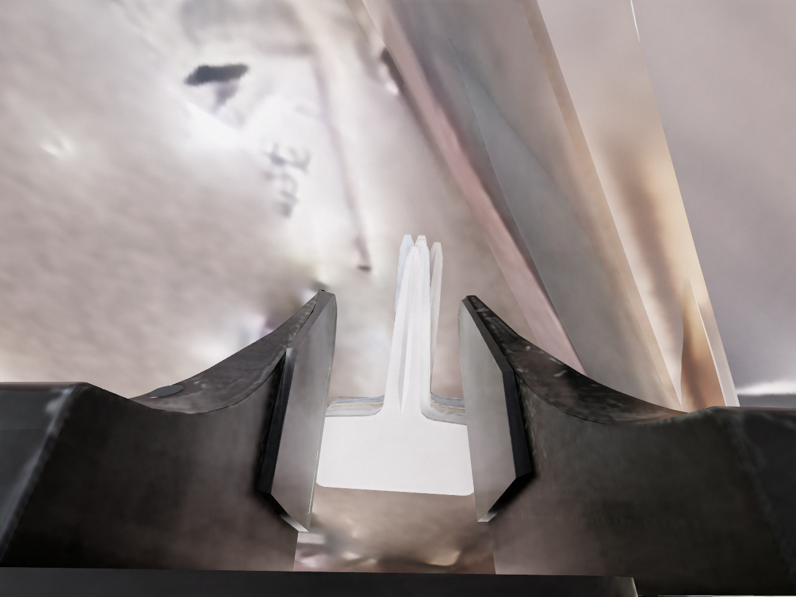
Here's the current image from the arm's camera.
Where does pixel (x=108, y=88) sit laterally compared with the fingertips? I need it in millimeters. 83 to the left
Where does pixel (x=22, y=295) sit laterally compared with the fingertips? I need it in millimeters. 131 to the left
Where does pixel (x=65, y=170) sit laterally compared with the fingertips? I need it in millimeters. 103 to the left
